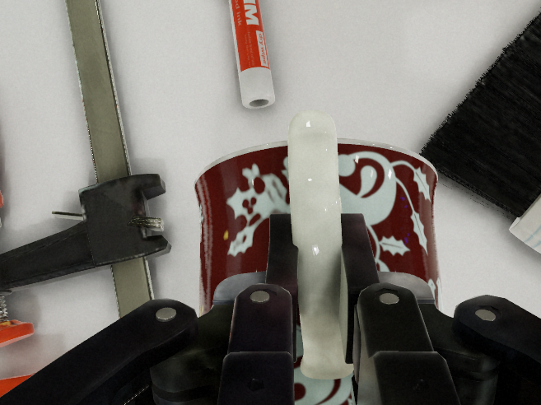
The depth of the point at <80, 187> exceeds that of the point at <270, 211> by 15.9cm.
The depth of the marker at <245, 11> exceeds that of the point at <343, 196> by 15.8cm.
The depth of the point at <445, 162> exceeds that of the point at <380, 385> by 23.5cm.
The depth of the point at <133, 155> is 35.7cm.
